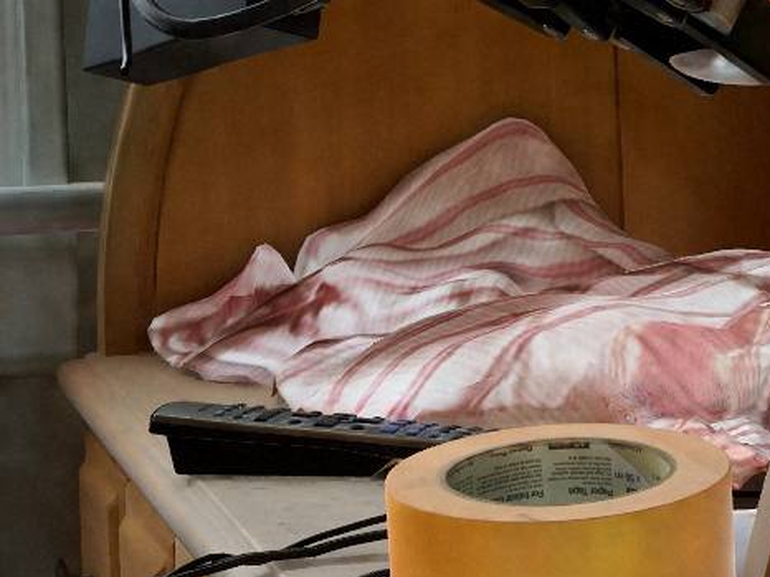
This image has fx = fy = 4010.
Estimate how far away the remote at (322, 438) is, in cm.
177.5
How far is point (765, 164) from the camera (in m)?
2.16
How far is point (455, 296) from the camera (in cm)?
200.2
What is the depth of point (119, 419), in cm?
190.9
